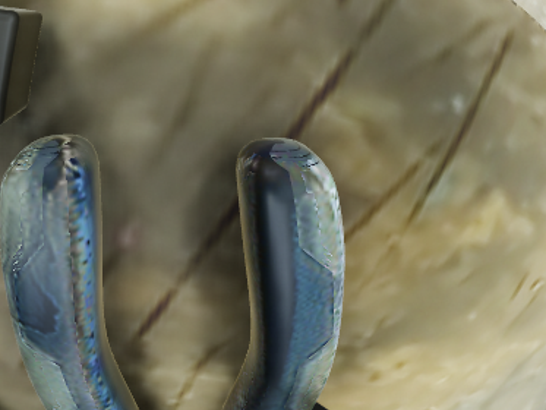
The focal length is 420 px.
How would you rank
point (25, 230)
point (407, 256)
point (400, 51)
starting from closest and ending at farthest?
point (25, 230) < point (400, 51) < point (407, 256)

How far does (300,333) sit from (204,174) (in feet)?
0.108

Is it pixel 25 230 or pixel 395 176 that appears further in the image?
pixel 395 176

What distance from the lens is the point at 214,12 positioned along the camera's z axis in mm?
64

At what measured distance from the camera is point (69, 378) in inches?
2.61

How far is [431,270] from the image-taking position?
0.322 feet

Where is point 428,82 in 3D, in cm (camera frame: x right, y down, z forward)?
(3.1, -2.4, 7.8)

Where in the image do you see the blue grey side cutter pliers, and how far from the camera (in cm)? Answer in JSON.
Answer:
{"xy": [91, 381], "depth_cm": 6.9}

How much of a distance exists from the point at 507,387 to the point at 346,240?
10.7 centimetres

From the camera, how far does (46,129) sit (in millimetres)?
65

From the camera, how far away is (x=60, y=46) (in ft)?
0.197

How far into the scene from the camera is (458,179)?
89 millimetres

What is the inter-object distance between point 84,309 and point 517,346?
135mm

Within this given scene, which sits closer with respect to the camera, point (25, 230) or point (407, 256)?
point (25, 230)

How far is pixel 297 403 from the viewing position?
0.264 feet

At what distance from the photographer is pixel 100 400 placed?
0.071 metres

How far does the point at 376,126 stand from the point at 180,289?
2.01 inches

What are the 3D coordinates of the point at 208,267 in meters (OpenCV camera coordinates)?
(-0.013, 0.013, 0.084)
